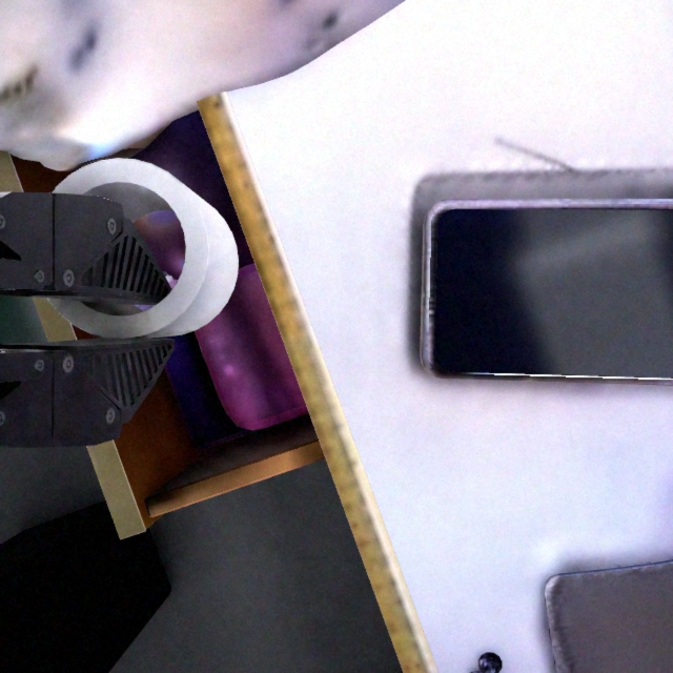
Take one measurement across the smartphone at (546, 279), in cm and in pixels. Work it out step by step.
Physical size ≈ 7.5 cm
Edge pixels: (546, 199), (546, 381)
Size in the image = 381 − 199 = 182 px
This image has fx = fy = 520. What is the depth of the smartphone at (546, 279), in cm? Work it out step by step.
Depth = focal length × physical size / size in the image = 520 × 7.5 / 182 = 21.4 cm
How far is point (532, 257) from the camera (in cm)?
21.5
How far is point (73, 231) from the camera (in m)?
0.137
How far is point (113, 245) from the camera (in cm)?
15.7
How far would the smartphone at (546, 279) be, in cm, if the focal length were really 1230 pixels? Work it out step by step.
Depth = focal length × physical size / size in the image = 1230 × 7.5 / 182 = 50.7 cm
